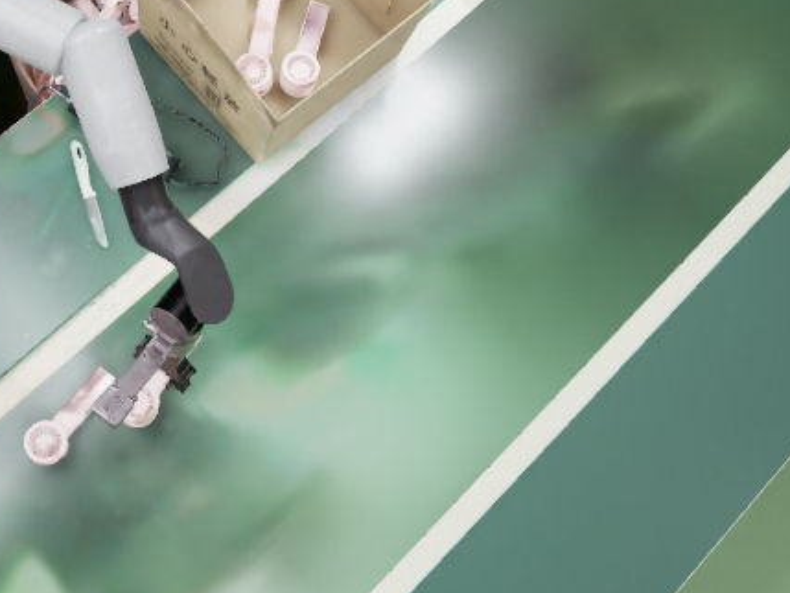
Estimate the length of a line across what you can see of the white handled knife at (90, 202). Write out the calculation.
True size ~ 17.8 cm
Endpoints: (74, 139), (101, 244)
Size in the image = sqrt((101 - 74)**2 + (244 - 139)**2) = 108 px
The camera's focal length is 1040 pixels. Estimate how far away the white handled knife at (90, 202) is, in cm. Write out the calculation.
Distance = focal length * true size / size in the image = 1040 * 17.8 / 108 = 171.4 cm
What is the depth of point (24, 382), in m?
1.565
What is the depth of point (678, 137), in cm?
180.6
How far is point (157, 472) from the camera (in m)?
1.560
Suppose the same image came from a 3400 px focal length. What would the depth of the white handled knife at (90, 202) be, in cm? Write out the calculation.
Distance = focal length * true size / size in the image = 3400 * 17.8 / 108 = 560.4 cm
